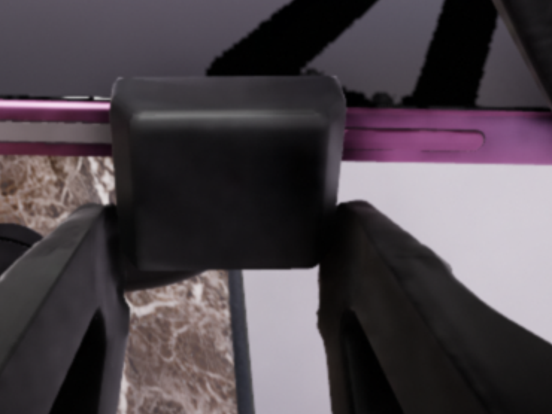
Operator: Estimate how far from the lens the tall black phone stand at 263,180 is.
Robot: 8.0cm
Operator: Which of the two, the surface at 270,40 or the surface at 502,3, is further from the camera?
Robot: the surface at 270,40
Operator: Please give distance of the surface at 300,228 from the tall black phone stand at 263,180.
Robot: 0.8cm
